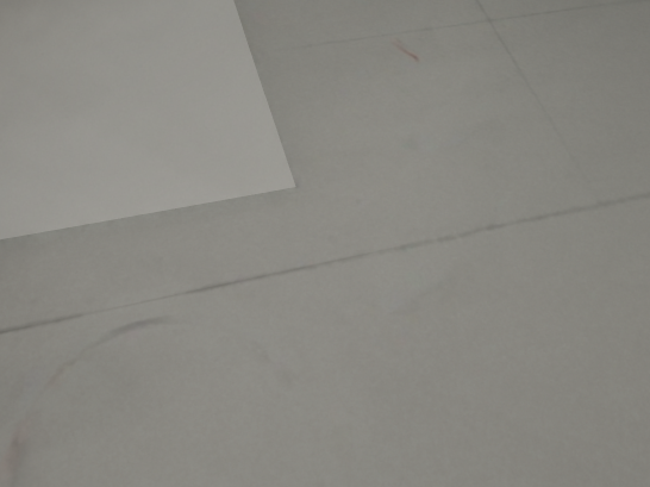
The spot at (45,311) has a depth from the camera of 185 millimeters.
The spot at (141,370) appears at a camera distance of 179 millimeters.
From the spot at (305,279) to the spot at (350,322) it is 19 millimeters.
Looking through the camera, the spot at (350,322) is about 195 millimeters away.
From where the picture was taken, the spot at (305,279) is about 201 millimeters away.
